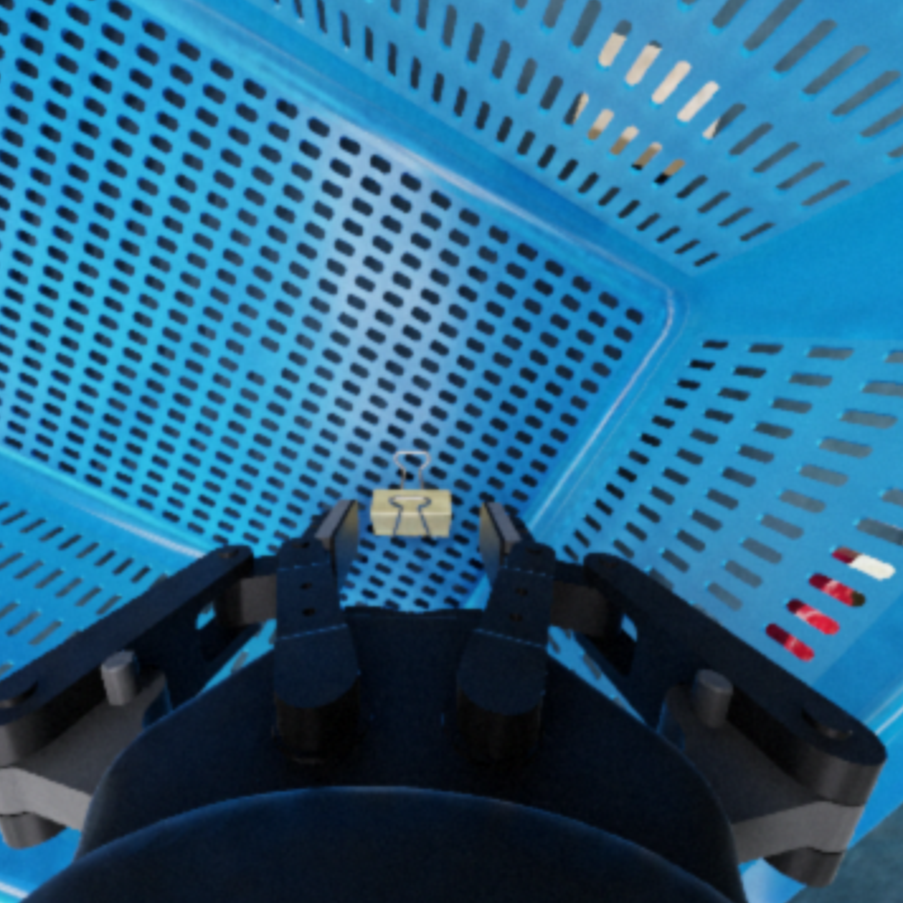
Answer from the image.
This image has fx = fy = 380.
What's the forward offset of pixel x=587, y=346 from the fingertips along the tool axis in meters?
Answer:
0.017 m
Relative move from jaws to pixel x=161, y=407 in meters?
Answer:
left by 0.107 m / up by 0.045 m / forward by 0.016 m
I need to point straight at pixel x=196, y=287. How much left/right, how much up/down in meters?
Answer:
left by 0.087 m / up by 0.091 m
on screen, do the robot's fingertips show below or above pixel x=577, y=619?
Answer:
above
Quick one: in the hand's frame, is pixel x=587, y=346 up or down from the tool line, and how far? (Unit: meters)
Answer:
up by 0.069 m
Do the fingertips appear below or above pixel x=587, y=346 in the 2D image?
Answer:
below
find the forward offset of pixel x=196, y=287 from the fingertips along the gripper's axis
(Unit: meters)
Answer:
0.020 m
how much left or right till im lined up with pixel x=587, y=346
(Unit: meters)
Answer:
right by 0.064 m
